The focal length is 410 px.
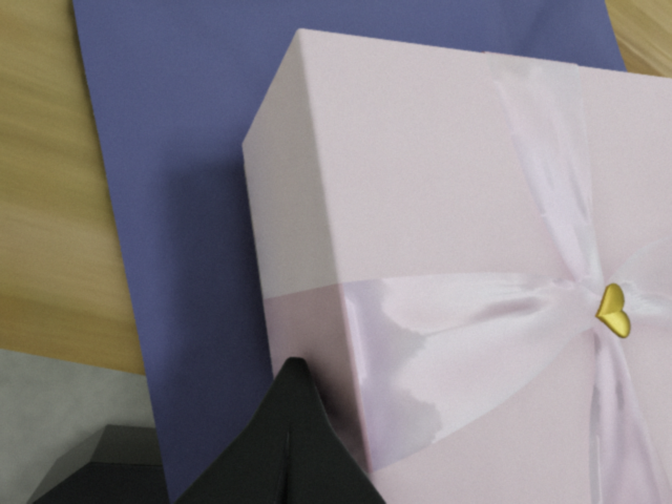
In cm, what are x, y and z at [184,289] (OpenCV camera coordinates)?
(-5.5, 1.4, 14.7)

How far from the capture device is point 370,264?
87 mm

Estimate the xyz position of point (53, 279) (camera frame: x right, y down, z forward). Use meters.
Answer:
(-0.093, 0.009, 0.133)

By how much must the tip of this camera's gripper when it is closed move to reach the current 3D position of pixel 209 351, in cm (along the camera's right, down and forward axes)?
(-3.5, 0.3, 3.9)

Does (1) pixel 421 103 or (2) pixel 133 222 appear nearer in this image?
(1) pixel 421 103

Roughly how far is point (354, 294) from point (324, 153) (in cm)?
3.0

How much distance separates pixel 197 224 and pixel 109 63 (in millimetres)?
64

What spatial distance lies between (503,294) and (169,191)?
11.9 centimetres

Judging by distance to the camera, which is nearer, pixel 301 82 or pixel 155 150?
pixel 301 82

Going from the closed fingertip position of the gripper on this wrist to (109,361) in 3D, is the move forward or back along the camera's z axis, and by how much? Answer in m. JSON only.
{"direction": "forward", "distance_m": 0.027}

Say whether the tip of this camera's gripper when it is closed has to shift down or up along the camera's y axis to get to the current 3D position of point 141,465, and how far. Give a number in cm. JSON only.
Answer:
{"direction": "down", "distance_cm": 26.4}

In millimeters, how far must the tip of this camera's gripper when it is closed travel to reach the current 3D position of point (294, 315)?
16

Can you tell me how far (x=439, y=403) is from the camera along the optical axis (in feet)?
0.285

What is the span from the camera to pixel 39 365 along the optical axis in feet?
2.385

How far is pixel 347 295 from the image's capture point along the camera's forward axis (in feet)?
0.272

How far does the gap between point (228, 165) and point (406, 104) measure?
0.085 metres

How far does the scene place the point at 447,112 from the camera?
102mm

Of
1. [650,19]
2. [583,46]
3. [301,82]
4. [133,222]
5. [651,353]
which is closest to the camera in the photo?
[301,82]

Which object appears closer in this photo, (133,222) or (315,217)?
(315,217)

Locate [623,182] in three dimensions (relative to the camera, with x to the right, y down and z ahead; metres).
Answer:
(0.091, -0.022, 0.128)

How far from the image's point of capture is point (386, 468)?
8.1 centimetres

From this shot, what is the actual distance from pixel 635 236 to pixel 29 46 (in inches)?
8.28

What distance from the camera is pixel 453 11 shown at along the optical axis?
0.218 m

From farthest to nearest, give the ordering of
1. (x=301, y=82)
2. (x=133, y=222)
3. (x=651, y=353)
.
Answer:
(x=133, y=222)
(x=651, y=353)
(x=301, y=82)

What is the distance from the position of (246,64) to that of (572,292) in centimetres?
14.6

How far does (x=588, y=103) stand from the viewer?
127 millimetres

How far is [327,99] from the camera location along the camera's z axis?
8.9cm
